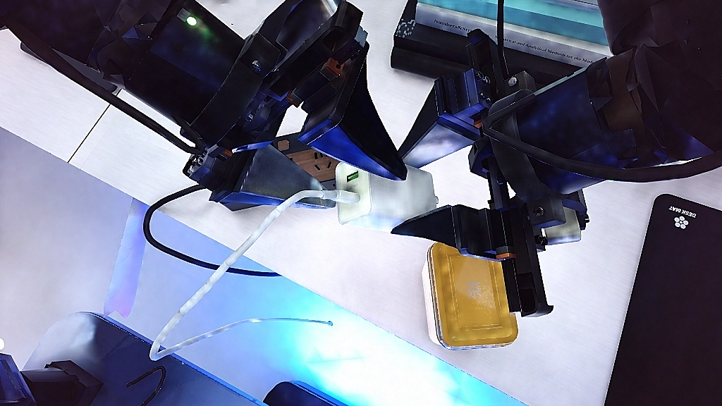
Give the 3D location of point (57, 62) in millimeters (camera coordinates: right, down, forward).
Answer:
(-137, -63, 185)

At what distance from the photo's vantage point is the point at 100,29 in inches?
6.74

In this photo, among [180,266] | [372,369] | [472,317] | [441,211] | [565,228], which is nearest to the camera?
[441,211]

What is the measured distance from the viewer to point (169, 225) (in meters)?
1.308

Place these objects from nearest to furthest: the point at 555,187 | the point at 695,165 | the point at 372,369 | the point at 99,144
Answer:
the point at 695,165 < the point at 555,187 < the point at 99,144 < the point at 372,369

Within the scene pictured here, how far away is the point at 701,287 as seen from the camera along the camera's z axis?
41.8cm

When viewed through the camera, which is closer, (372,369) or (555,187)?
(555,187)

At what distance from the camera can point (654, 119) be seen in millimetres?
162

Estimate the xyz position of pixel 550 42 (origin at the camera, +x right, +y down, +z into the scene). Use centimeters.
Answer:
(20.5, -17.4, 44.4)

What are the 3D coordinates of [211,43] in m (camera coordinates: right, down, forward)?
(-0.069, -0.074, 0.191)

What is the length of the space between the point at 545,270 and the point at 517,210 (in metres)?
0.254

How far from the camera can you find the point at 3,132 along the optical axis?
4.840 ft

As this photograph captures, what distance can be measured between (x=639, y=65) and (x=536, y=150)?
50 millimetres

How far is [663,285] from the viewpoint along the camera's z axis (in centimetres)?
42.2

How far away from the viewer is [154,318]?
1.224 m

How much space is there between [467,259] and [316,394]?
2.733 ft

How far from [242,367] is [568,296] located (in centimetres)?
98.5

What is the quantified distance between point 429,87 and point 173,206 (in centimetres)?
35.0

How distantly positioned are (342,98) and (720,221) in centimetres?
46.9

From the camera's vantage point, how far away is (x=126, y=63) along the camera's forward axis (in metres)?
0.181

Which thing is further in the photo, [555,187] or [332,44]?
[555,187]

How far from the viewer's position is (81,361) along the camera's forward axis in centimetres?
45.9

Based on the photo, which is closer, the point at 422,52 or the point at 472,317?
the point at 472,317
